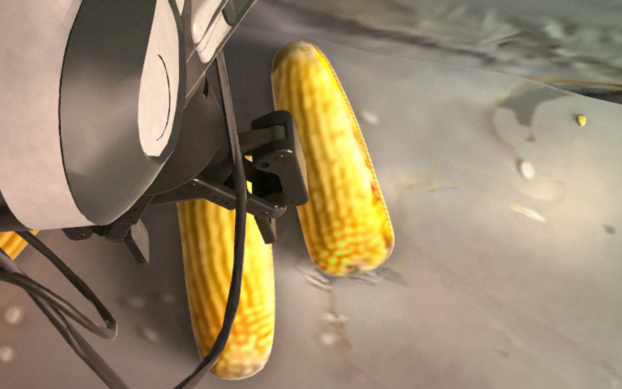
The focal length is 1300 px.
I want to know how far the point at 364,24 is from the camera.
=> 34.9 in
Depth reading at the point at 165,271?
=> 34.5 in
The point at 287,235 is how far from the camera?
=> 34.4 in
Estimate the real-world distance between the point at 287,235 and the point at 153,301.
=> 3.9 in
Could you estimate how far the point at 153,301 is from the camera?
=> 34.2 in
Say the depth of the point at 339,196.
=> 32.3 in
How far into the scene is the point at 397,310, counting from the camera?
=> 33.1 in
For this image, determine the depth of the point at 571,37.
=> 31.8 in
